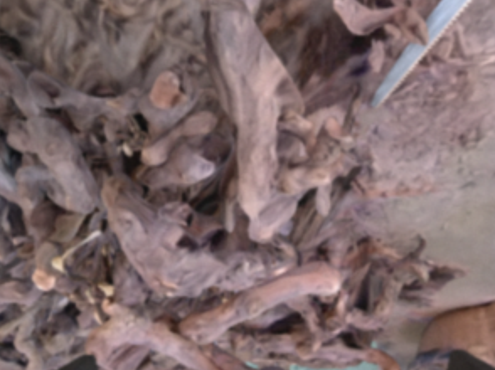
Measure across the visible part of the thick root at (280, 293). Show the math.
Actual size ≈ 22.5 cm
Opposite edges: (178, 334), (340, 270)
Apparent size = √((340 - 178)² + (334 - 270)²) = 174 px
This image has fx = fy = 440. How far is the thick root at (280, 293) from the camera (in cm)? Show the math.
Distance = focal length · actual size / apparent size = 440 · 22.5 / 174 = 56.9 cm
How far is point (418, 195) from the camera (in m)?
0.91
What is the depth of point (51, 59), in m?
0.53
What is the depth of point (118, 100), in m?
0.47
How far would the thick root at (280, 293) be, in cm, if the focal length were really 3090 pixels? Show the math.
Distance = focal length · actual size / apparent size = 3090 · 22.5 / 174 = 399.6 cm
